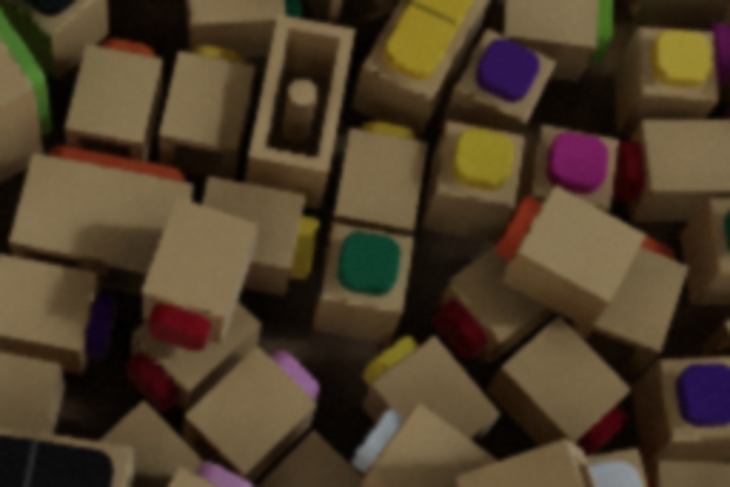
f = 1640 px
**Question:** What gripper opening do I need for the tan brick at [574, 263]?
**Answer:** 12 millimetres

